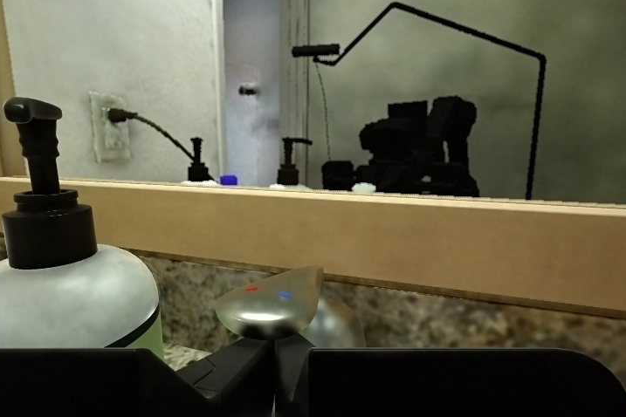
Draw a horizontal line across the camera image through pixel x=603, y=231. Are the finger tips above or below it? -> Below
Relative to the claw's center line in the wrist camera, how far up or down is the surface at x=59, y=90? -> Up: 14.9 cm
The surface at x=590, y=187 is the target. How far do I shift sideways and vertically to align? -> Right: 17.5 cm, up: 5.5 cm
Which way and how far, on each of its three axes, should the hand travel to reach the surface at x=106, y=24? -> Left: 15.2 cm, up: 19.3 cm, forward: 15.7 cm
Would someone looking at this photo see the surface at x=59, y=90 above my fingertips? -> Yes
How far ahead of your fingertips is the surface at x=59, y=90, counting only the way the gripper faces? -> 18.3 cm
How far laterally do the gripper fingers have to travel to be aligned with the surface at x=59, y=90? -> Left: 21.0 cm
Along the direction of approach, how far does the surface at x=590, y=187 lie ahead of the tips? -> 8.1 cm
